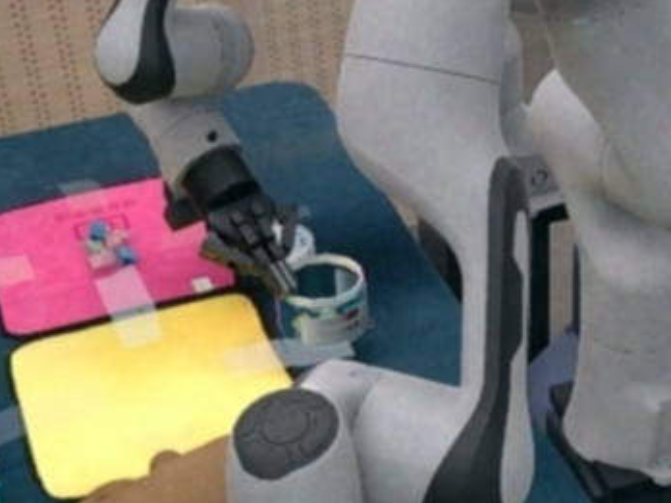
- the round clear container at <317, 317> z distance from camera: 1.6 m
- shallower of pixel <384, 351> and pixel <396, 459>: pixel <396, 459>
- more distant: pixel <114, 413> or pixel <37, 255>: pixel <37, 255>
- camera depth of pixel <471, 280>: 1.0 m
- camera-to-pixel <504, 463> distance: 1.0 m
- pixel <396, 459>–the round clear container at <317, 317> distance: 0.6 m
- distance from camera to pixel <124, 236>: 1.9 m
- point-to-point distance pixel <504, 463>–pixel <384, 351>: 0.7 m
